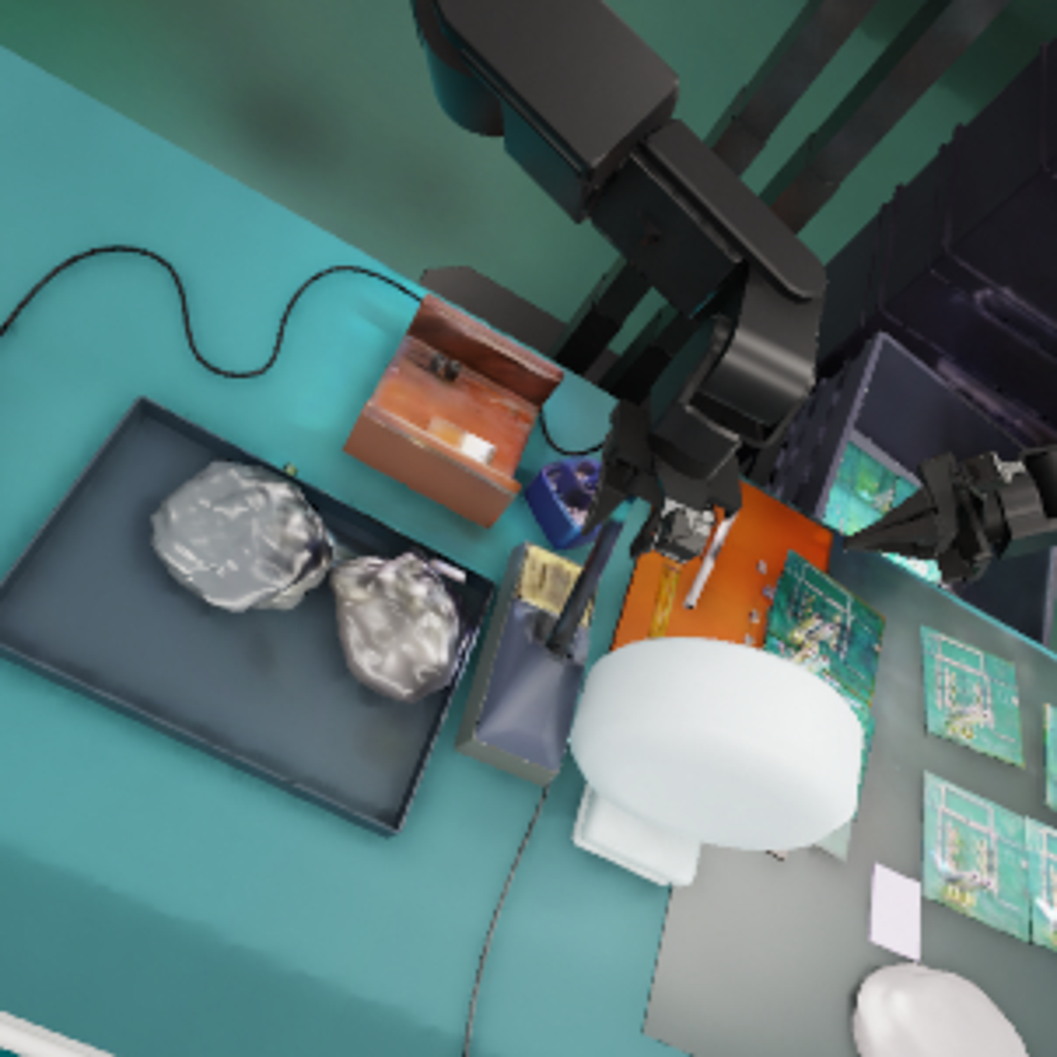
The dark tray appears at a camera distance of 66.6cm.
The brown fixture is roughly 14.7cm across.
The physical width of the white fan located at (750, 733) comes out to 19.0cm.
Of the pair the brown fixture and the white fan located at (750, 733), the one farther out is the brown fixture.
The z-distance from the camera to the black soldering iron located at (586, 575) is 72.2cm.
